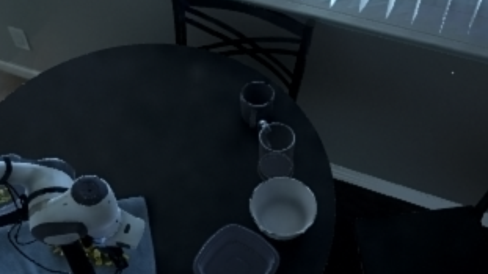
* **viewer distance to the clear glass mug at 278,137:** 1.53m.
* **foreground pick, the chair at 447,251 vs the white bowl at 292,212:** The white bowl.
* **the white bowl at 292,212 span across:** 0.15m.
